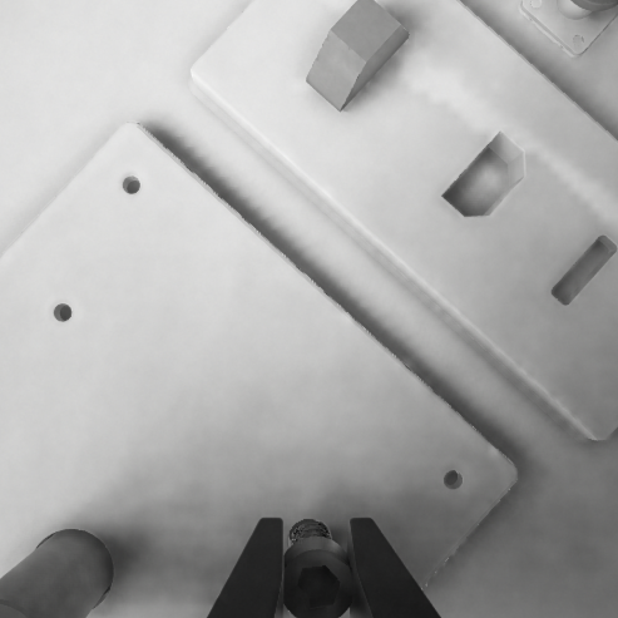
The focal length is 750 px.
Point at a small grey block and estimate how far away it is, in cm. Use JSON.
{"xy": [366, 53], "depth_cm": 14.0}
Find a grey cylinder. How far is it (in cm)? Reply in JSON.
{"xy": [48, 593], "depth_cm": 12.1}
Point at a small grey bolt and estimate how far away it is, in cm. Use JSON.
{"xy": [311, 549], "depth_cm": 12.5}
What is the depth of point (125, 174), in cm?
15.6
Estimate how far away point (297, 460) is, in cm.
15.3
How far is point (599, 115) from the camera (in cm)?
16.4
